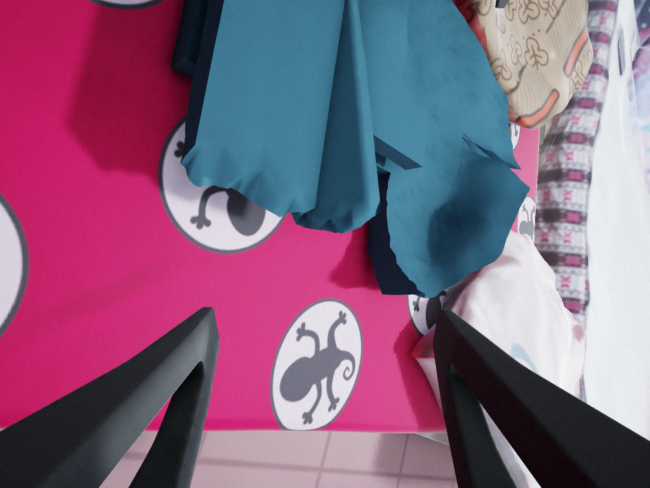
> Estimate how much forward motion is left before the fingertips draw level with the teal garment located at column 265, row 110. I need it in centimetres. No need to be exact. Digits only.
18
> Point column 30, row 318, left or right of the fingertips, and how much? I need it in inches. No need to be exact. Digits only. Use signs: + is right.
-6
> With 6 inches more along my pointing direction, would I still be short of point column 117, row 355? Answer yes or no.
No.
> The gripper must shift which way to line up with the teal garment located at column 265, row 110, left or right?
left
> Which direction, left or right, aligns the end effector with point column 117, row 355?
left
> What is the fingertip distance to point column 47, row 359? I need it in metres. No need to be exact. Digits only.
0.20
